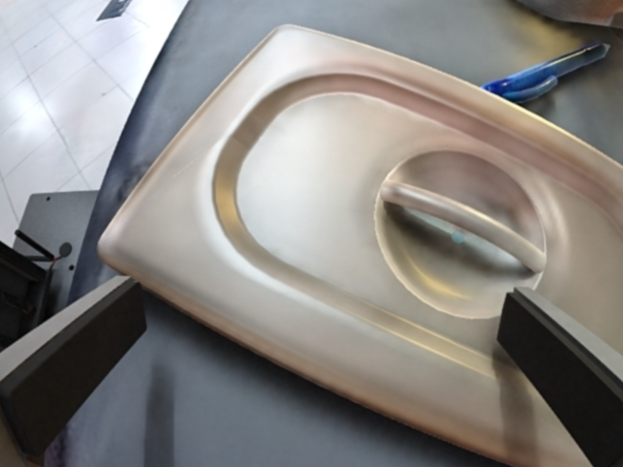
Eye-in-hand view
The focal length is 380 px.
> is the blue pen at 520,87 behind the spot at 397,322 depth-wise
Yep
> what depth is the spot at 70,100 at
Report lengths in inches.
50.6 in
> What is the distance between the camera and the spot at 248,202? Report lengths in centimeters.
10.3 cm
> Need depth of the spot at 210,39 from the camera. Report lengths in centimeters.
15.3 cm
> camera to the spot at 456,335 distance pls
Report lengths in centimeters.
8.6 cm
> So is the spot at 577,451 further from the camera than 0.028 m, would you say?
Yep
